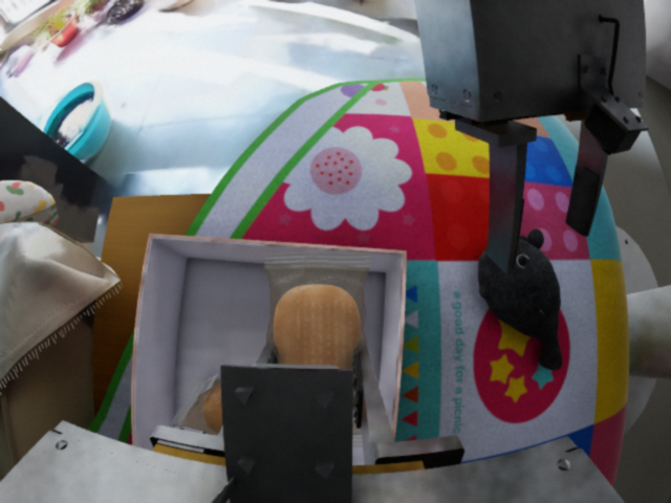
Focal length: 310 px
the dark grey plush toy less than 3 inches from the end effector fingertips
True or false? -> false
